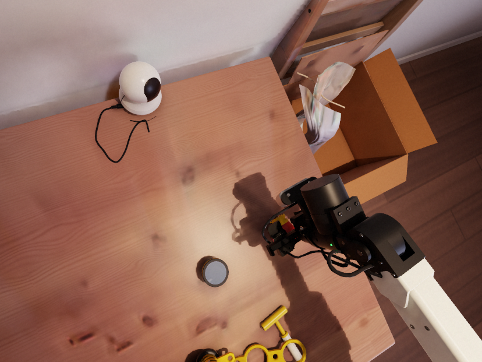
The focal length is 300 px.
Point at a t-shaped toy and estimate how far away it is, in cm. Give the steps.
Pixel: (272, 317)
Opposite edges: (271, 314), (291, 338)
Size in the image = √((291 - 271)² + (338 - 314)²) = 31 px
Physical size ≈ 6.2 cm
Distance = focal length × physical size / size in the image = 300 × 6.2 / 31 = 60.0 cm
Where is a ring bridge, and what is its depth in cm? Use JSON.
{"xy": [280, 360], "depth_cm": 58.3}
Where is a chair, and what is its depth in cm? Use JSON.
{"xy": [343, 11], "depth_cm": 73.7}
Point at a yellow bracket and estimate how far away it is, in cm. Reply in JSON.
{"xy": [222, 358], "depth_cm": 54.6}
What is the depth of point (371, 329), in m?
0.66
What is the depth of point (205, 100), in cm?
67.5
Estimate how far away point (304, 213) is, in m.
0.48
